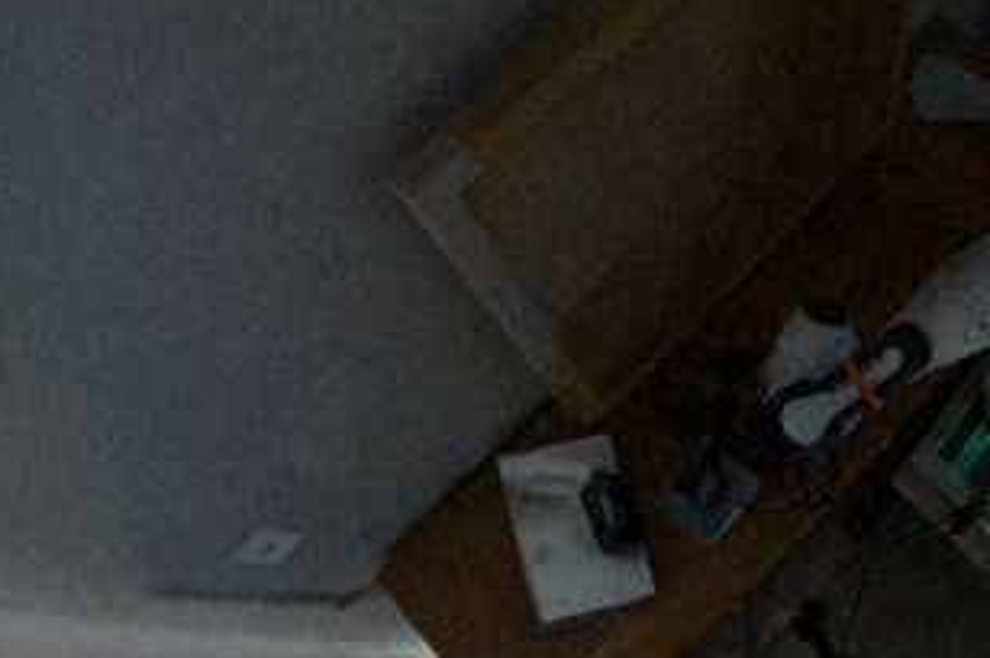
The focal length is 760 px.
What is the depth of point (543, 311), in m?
0.942
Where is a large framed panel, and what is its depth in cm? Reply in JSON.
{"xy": [759, 85], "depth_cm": 86.1}
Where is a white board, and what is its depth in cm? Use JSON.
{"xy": [591, 511], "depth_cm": 130.4}
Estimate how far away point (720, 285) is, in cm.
127.3
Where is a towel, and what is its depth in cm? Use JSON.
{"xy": [949, 85], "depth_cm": 125.2}
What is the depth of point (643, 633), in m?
1.241
